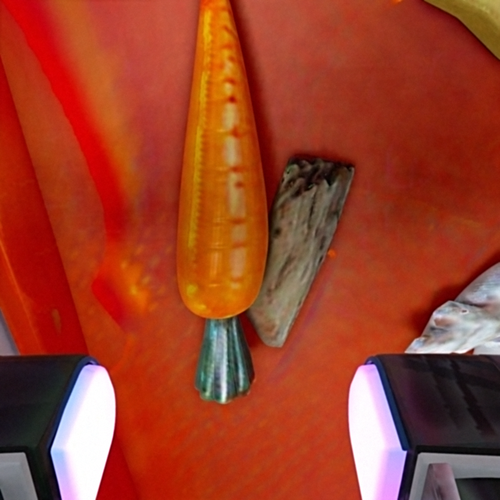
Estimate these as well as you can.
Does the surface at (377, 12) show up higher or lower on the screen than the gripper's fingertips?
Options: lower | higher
higher
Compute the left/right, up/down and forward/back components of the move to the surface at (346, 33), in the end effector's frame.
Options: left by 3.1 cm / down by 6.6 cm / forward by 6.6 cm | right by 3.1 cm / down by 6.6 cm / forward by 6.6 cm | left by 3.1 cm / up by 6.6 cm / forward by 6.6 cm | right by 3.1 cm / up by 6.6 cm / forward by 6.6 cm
right by 3.1 cm / up by 6.6 cm / forward by 6.6 cm
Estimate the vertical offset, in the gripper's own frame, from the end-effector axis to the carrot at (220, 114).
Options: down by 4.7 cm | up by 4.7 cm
up by 4.7 cm
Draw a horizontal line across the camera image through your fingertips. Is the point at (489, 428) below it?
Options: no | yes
yes
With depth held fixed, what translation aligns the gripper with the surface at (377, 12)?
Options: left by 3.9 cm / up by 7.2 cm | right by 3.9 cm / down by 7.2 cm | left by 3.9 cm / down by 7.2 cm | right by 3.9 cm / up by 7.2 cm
right by 3.9 cm / up by 7.2 cm
